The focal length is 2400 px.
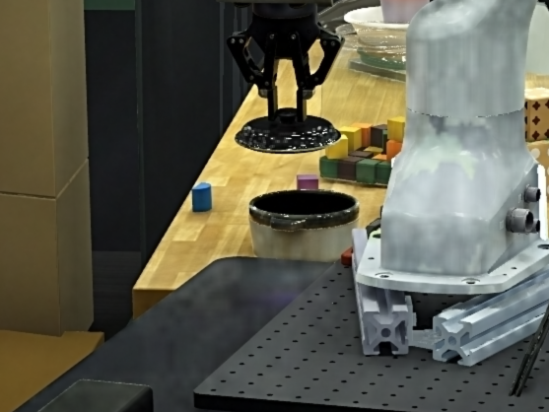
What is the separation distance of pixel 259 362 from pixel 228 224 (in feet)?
2.369

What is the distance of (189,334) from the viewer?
226.4 cm

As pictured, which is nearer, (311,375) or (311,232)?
(311,375)

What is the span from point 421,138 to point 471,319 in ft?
0.642

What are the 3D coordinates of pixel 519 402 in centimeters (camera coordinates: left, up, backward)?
(-20.4, -16.4, -200.4)

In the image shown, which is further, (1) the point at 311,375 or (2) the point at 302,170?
(2) the point at 302,170

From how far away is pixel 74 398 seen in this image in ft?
6.500

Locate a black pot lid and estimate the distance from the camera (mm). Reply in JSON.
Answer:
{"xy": [252, 137], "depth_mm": 2771}

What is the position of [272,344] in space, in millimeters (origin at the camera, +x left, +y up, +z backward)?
(2, -125, -2176)

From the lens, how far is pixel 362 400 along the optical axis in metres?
2.017

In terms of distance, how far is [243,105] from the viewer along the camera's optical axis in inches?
137.52

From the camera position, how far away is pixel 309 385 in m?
2.058

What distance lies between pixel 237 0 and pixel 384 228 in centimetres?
58.2

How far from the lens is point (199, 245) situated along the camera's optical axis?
274.4 centimetres

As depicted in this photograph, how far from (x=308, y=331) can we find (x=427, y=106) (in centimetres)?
23.3

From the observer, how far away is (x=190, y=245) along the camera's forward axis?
2744 millimetres

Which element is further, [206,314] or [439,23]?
[206,314]

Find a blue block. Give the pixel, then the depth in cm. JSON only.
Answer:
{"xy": [204, 205], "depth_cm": 289.1}

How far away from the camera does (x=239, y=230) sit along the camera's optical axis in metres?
2.810
